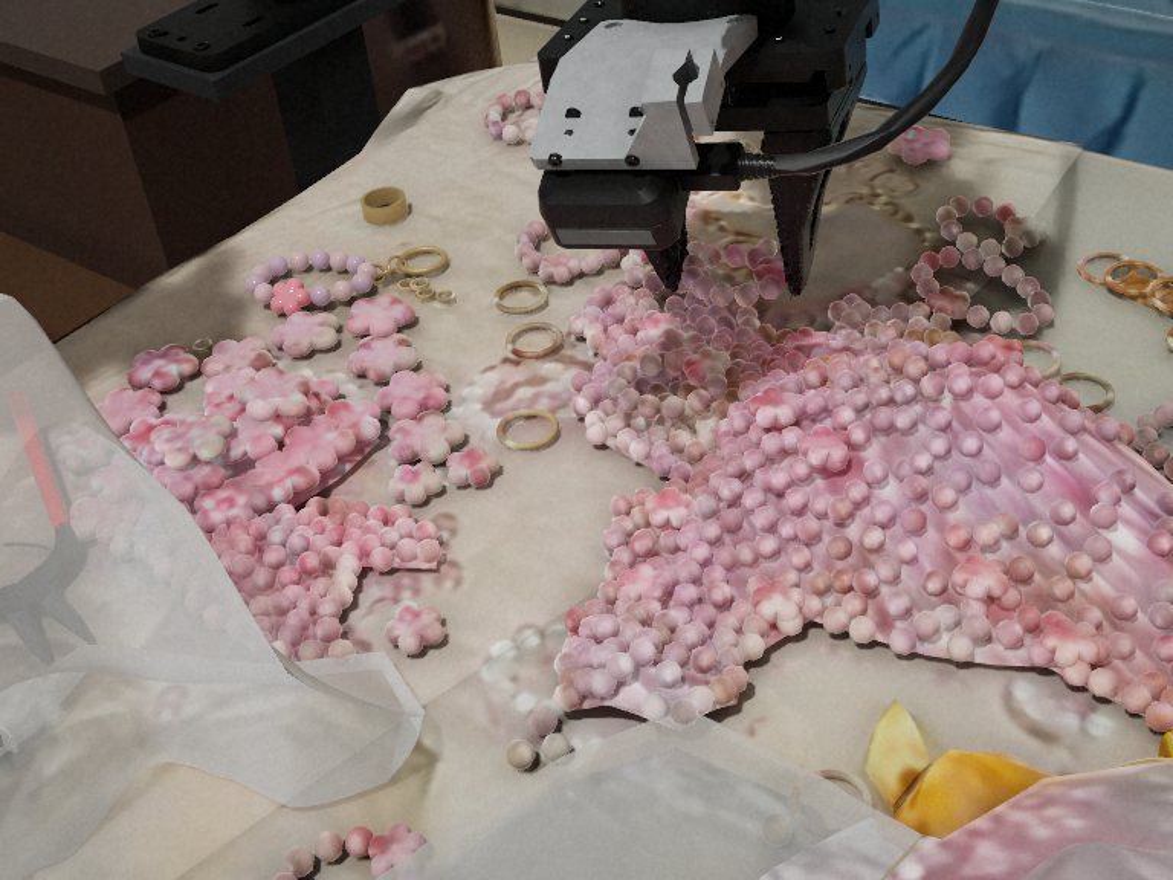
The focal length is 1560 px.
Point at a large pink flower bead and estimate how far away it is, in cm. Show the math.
Position in the image: (397, 350)
Opposite edges: (346, 362), (418, 354)
Size in the image = √((418 - 346)² + (362 - 354)²) = 72 px
True size ≈ 2.8 cm
Distance = focal length × true size / size in the image = 1560 × 2.8 / 72 = 60.7 cm
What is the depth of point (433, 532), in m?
0.517
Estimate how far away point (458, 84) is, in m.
0.803
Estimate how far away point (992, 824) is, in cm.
39.1
